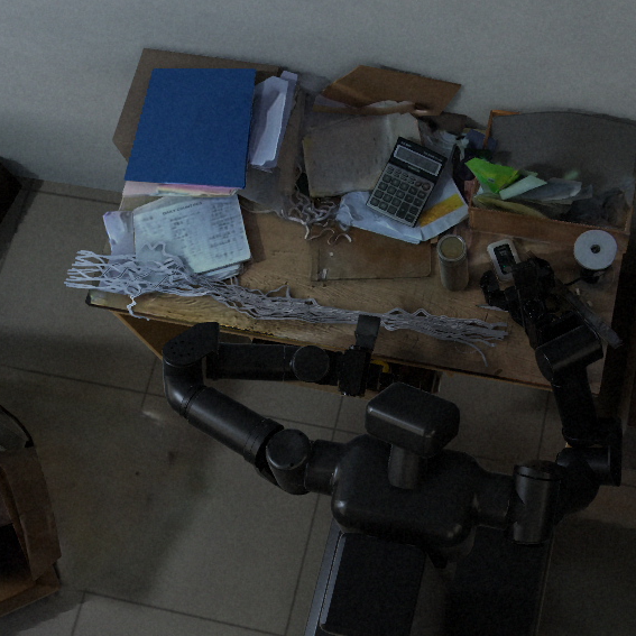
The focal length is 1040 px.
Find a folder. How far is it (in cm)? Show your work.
Pixel: (213, 125)
Opposite edges: (135, 132), (284, 132)
Span in pixels = 284 - 135 = 149 px
Actual span ≈ 34.0 cm
Depth = focal length × actual span / span in pixels = 1040 × 34.0 / 149 = 237.3 cm
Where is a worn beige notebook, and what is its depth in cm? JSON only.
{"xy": [348, 159], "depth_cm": 246.9}
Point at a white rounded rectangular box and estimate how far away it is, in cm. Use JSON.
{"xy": [505, 259], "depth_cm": 235.3}
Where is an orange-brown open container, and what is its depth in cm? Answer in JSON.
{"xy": [530, 229], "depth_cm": 233.1}
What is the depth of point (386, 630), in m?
1.658
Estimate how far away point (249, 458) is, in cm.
193.2
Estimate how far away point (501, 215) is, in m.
2.294
